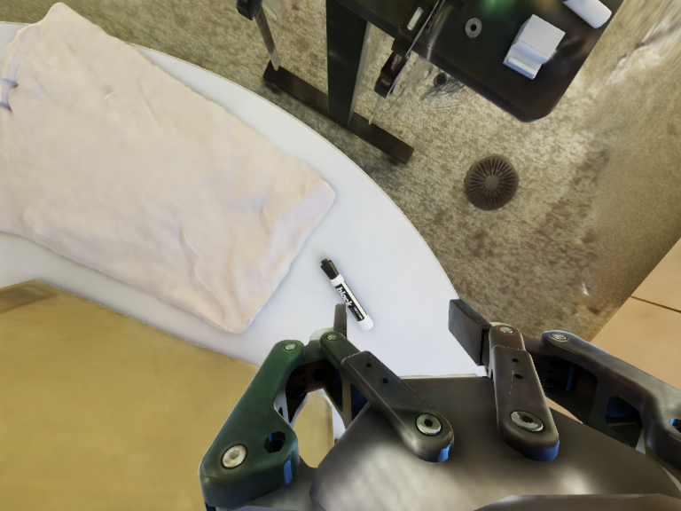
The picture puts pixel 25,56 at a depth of 29.0 cm.
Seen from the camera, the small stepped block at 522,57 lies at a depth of 29.6 cm.
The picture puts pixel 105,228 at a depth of 34.1 cm.
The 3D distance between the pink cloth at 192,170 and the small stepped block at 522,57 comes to 42.5 cm.
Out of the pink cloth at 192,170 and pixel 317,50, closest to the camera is the pink cloth at 192,170.
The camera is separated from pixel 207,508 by 6.1 cm.
